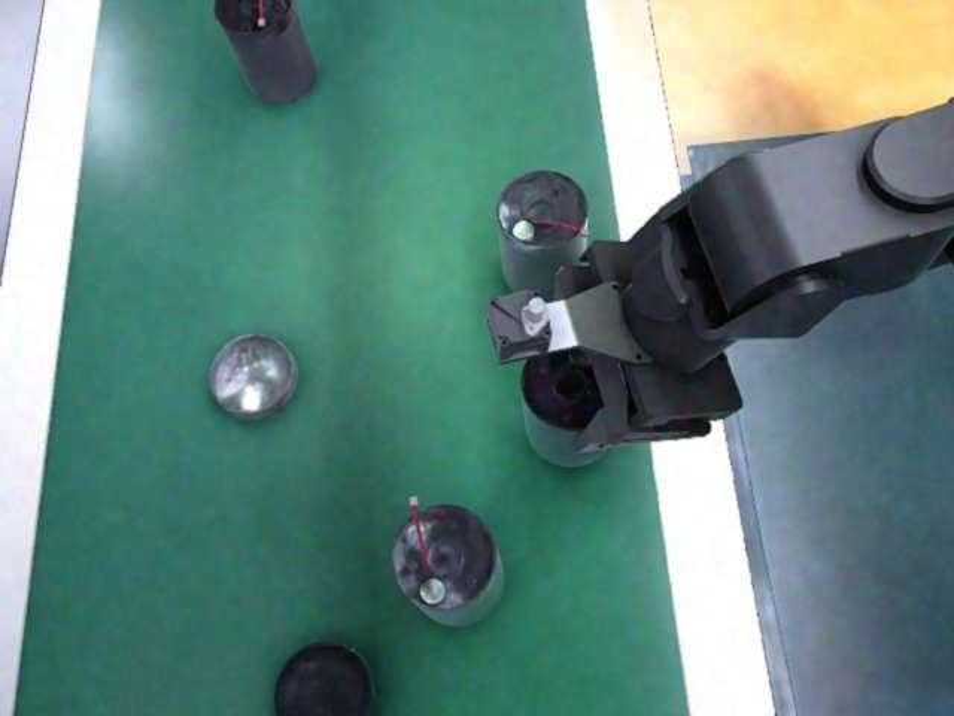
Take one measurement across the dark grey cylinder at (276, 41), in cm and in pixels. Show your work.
True size ≈ 5.7 cm
Edge pixels: (235, 57), (305, 31)
Apparent size = √((305 − 235)² + (57 − 31)²) = 75 px
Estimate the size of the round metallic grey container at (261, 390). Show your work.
True size ≈ 5.9 cm
Edge pixels: (219, 403), (288, 350)
Apparent size = √((288 − 219)² + (403 − 350)²) = 87 px
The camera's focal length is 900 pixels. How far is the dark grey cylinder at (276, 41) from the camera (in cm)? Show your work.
Distance from the camera = focal length × true size / apparent size = 900 × 5.7 / 75 = 68.4 cm
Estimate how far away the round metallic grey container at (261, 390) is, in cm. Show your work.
Distance from the camera = focal length × true size / apparent size = 900 × 5.9 / 87 = 61.0 cm
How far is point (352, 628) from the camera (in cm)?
56.4
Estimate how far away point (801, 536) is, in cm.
55.9
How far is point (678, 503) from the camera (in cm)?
57.5
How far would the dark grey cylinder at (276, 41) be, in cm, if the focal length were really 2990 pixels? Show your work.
Distance from the camera = focal length × true size / apparent size = 2990 × 5.7 / 75 = 227.2 cm
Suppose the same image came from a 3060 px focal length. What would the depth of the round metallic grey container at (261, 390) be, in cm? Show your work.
Distance from the camera = focal length × true size / apparent size = 3060 × 5.9 / 87 = 207.5 cm
